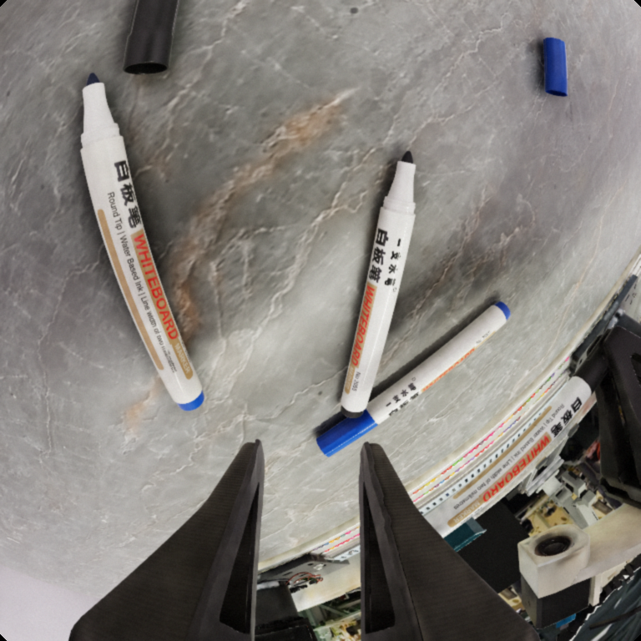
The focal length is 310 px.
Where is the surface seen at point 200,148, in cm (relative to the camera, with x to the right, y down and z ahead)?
(-3.8, -5.4, 8.2)

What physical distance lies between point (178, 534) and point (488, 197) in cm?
17.5

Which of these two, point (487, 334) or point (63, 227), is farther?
point (487, 334)

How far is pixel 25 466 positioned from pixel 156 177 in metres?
0.185

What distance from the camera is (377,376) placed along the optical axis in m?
0.163

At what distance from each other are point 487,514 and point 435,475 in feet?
5.063

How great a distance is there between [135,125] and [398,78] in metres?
0.093

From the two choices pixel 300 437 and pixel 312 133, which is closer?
pixel 312 133

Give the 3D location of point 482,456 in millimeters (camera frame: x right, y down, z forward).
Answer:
(199, 166, 317)

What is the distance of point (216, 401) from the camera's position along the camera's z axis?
13.4 centimetres

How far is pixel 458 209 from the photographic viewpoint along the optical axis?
12.7 cm

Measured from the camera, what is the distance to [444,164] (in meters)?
0.113

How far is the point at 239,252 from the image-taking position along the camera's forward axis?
10.4cm

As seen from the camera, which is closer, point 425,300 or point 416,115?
point 416,115

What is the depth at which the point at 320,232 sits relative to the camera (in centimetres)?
11.1

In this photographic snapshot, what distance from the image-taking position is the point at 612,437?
3.94 inches

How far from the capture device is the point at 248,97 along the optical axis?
78mm

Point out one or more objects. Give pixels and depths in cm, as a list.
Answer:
- blue pen cap (348, 430): 16.2 cm
- white pen (152, 299): 8.9 cm
